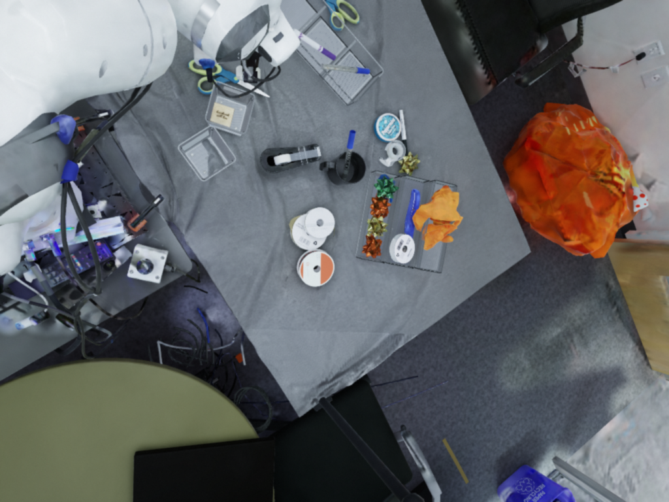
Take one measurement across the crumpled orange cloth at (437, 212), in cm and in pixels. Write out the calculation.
Physical size ~ 13.4 cm
Edges: (432, 196), (448, 242)
Size in the image = sqrt((448 - 432)**2 + (242 - 196)**2) = 49 px
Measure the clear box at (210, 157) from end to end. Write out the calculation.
Physical size ~ 10.1 cm
Edges: (194, 135), (220, 171)
Size in the image = sqrt((220 - 194)**2 + (171 - 135)**2) = 44 px
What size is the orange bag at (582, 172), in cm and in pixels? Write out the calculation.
Physical size ~ 64.9 cm
Edges: (526, 221), (619, 142)
Size in the image = sqrt((619 - 526)**2 + (221 - 142)**2) = 122 px
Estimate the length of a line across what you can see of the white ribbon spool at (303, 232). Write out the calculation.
Physical size ~ 10.4 cm
Edges: (291, 219), (317, 247)
Size in the image = sqrt((317 - 291)**2 + (247 - 219)**2) = 38 px
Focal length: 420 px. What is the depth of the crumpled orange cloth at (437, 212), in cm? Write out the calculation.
Distance = focal length * physical size / size in the image = 420 * 13.4 / 49 = 114.9 cm
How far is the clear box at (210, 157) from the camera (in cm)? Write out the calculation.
Distance = focal length * physical size / size in the image = 420 * 10.1 / 44 = 96.4 cm
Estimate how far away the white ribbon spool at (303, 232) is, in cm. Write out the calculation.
Distance = focal length * physical size / size in the image = 420 * 10.4 / 38 = 114.9 cm
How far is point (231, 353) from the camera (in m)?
1.830
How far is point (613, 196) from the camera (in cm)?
201.6
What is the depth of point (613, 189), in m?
2.006
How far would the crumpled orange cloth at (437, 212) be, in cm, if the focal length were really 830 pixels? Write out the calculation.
Distance = focal length * physical size / size in the image = 830 * 13.4 / 49 = 227.0 cm
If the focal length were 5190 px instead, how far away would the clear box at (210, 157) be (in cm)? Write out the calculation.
Distance = focal length * physical size / size in the image = 5190 * 10.1 / 44 = 1191.3 cm
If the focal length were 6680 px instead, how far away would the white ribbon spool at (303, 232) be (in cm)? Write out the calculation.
Distance = focal length * physical size / size in the image = 6680 * 10.4 / 38 = 1828.2 cm
